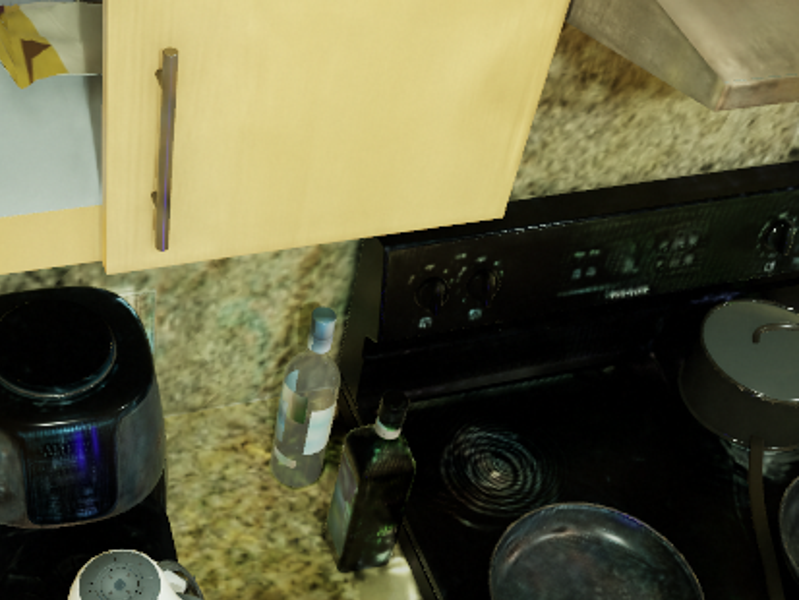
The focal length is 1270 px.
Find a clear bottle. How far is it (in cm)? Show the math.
Pixel: (308, 446)
Edges: (276, 412), (332, 423)
Apparent size = sqrt((332 - 276)^2 + (423 - 412)^2) = 57 px
Real size: about 7.5 cm
Distance from the camera = focal length * real size / apparent size = 1270 * 7.5 / 57 = 167.1 cm
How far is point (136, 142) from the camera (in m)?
1.067
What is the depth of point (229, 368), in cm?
180.0
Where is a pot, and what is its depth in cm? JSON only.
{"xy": [732, 405], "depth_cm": 179.8}
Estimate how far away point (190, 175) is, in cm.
111.3
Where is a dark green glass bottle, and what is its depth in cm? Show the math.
Pixel: (368, 523)
Edges: (334, 488), (406, 504)
Apparent size = sqrt((406 - 334)^2 + (504 - 488)^2) = 74 px
Real size: about 9.4 cm
Distance from the camera = focal length * real size / apparent size = 1270 * 9.4 / 74 = 161.3 cm
